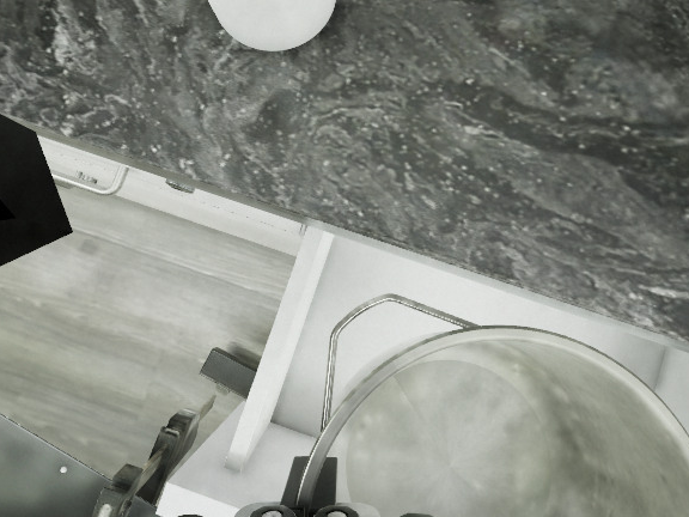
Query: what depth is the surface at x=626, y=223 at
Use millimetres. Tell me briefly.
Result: The depth of the surface at x=626, y=223 is 187 mm.
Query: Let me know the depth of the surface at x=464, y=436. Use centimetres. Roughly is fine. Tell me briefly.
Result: Seen from the camera, the surface at x=464, y=436 lies at a depth of 16 cm.
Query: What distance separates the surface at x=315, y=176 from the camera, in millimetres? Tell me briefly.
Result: Along the camera's viewing axis, the surface at x=315, y=176 is 189 mm out.
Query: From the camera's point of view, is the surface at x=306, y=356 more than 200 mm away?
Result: Yep
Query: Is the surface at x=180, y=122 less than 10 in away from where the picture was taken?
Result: Yep
